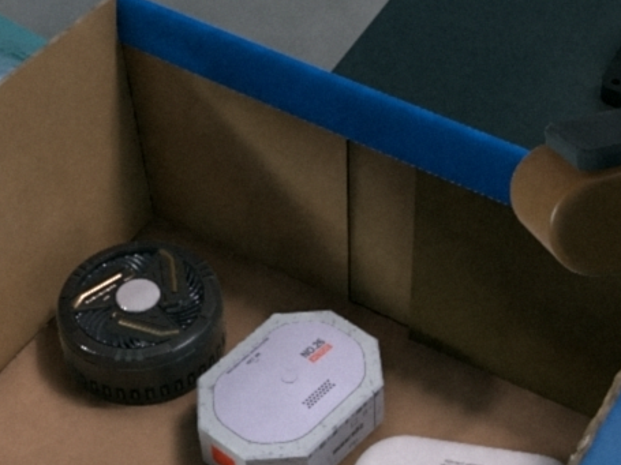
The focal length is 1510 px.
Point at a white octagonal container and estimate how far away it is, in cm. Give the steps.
Position in the image: (302, 364)
Edges: (237, 345), (344, 456)
Apparent span = √((344 − 237)² + (456 − 345)²) = 154 px
Actual span ≈ 5.4 cm
Distance = focal length × actual span / apparent span = 1510 × 5.4 / 154 = 52.9 cm
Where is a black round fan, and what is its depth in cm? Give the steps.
Position in the image: (169, 321)
Edges: (60, 339), (223, 307)
Apparent span = √((223 − 60)² + (339 − 307)²) = 166 px
Actual span ≈ 5.9 cm
Distance = focal length × actual span / apparent span = 1510 × 5.9 / 166 = 53.7 cm
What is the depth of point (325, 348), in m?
0.527
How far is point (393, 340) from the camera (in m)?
0.559
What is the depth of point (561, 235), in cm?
22.0
